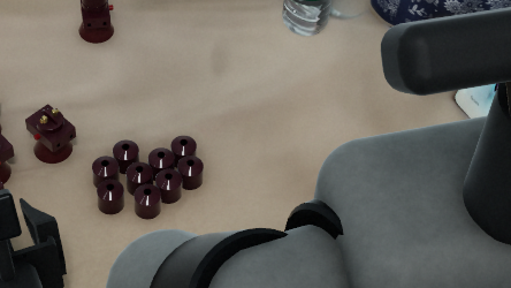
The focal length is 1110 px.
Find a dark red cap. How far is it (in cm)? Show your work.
Location: (165, 177)
Endpoints: (168, 169), (168, 203)
Size in the image = 203 - 169 = 34 px
Real size ≈ 3.9 cm
Depth = focal length · real size / size in the image = 1110 · 3.9 / 34 = 127.3 cm
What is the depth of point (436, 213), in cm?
61.8
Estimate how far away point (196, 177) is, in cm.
124.5
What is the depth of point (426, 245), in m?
0.604
